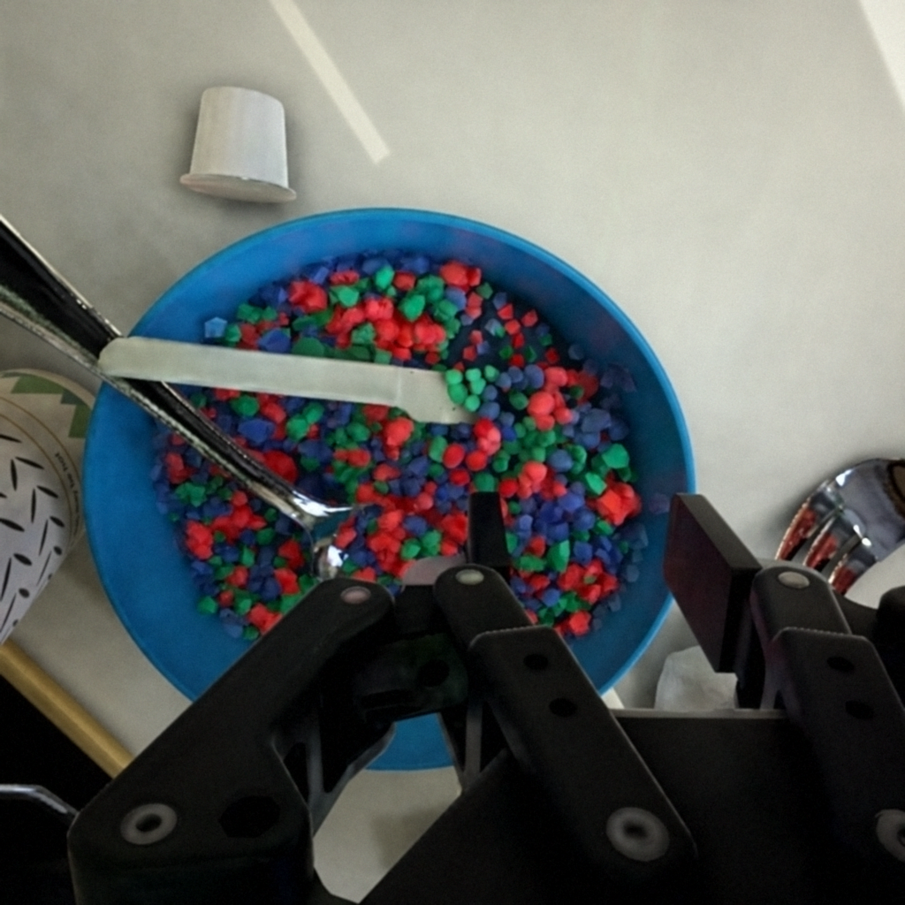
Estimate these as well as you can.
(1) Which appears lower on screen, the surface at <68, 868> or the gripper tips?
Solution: The surface at <68, 868>.
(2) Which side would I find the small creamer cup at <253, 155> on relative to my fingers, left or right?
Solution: Left.
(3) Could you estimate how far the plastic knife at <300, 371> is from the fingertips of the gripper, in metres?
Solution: 0.088 metres.
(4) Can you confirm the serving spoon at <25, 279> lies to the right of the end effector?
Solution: No.
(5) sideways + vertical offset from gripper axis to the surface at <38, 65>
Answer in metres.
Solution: 0.157 metres to the left, 0.108 metres up.
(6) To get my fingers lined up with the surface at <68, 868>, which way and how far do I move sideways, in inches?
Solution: 6.8 inches to the left.
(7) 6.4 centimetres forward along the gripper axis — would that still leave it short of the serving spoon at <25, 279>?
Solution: No.
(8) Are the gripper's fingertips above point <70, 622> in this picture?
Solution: Yes.
